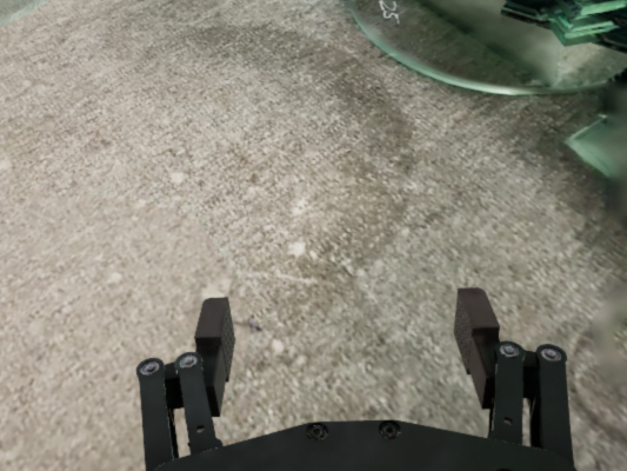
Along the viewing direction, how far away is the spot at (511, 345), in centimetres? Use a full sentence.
The estimated depth of the spot at (511, 345) from the camera is 15.2 cm.

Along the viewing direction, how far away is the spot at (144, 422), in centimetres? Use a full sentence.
The estimated depth of the spot at (144, 422) from the camera is 13.5 cm.

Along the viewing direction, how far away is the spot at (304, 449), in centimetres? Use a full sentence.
The estimated depth of the spot at (304, 449) from the camera is 12.3 cm.

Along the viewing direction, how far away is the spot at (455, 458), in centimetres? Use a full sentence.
The estimated depth of the spot at (455, 458) from the camera is 12.0 cm.

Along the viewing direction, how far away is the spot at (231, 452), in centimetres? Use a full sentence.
The estimated depth of the spot at (231, 452) from the camera is 12.3 cm.

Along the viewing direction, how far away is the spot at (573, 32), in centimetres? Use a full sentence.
The estimated depth of the spot at (573, 32) from the camera is 32.4 cm.

